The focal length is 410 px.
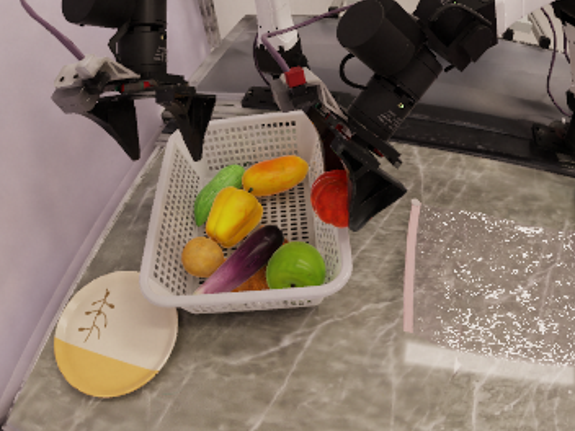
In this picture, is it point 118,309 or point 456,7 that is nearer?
point 456,7

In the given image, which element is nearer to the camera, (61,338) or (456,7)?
(456,7)

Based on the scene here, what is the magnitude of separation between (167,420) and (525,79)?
1066 millimetres

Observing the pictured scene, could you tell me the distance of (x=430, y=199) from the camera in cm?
67.6

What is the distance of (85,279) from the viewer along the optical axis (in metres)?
0.63

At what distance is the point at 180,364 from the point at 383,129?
398 millimetres

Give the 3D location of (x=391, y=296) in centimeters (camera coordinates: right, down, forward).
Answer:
(14.8, 11.4, 56.9)

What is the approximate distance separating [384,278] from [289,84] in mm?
329

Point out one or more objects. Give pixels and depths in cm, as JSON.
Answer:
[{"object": "red orange vegetable", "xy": [334, 208], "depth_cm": 46.6}, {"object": "clear plastic bag", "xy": [451, 273], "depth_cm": 57.5}, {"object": "purple eggplant", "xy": [240, 260], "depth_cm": 54.8}]

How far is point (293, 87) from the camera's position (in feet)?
1.28

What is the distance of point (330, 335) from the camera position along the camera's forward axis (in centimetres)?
54.0

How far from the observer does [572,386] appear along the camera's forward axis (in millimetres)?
445

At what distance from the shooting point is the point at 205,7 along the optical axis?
3.311 ft

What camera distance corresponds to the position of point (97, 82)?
33.5 cm

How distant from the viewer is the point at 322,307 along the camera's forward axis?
56.8 cm

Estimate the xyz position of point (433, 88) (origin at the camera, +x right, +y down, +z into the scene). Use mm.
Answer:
(334, -290, 879)

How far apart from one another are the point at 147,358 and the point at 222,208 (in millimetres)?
243

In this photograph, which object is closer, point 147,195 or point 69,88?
point 69,88
